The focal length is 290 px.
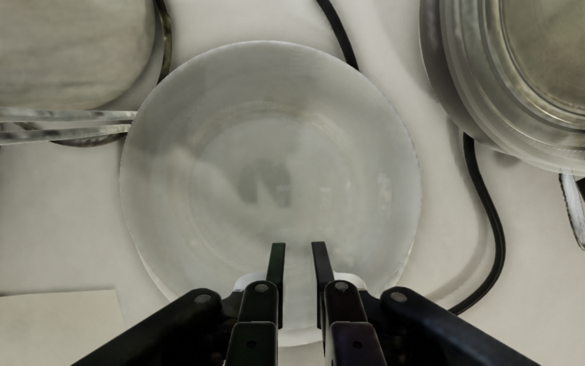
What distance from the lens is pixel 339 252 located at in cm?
18.0

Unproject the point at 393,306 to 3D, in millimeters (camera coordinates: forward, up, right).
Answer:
(92, -39, 32)

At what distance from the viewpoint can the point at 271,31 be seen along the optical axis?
0.17 metres

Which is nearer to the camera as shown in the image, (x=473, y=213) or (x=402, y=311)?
(x=402, y=311)

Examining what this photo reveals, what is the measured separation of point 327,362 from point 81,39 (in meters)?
0.15

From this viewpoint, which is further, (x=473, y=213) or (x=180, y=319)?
(x=473, y=213)

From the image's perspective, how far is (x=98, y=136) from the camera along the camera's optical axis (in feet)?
0.59

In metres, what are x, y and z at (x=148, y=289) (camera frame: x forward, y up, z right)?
(0.203, -0.074, -0.100)

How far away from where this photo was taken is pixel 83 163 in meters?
0.18

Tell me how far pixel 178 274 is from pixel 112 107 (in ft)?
0.36

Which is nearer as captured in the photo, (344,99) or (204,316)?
(204,316)

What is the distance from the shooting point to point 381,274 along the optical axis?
172 millimetres

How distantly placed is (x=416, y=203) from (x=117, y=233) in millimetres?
189

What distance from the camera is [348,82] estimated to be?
14.5cm

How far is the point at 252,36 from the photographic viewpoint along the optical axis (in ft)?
0.55

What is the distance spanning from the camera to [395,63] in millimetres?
169

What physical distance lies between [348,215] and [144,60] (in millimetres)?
148
